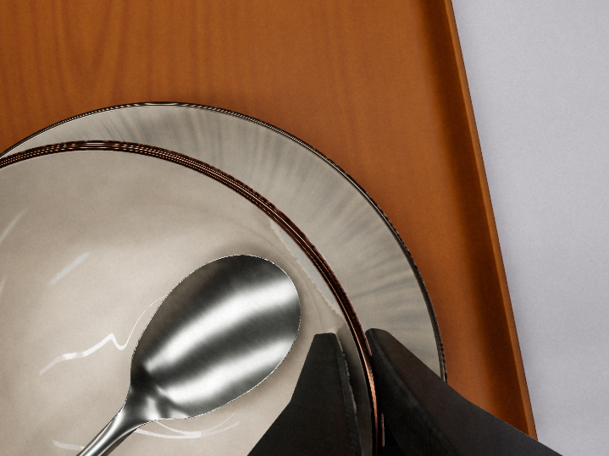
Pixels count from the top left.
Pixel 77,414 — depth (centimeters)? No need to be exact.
13 centimeters or so.
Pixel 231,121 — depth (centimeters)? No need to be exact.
13 centimeters or so.
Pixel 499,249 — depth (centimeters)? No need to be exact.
13 centimeters or so.
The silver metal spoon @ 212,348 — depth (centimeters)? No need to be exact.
11 centimeters or so.
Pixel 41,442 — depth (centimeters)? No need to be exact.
12 centimeters or so.
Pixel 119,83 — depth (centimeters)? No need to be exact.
16 centimeters or so.
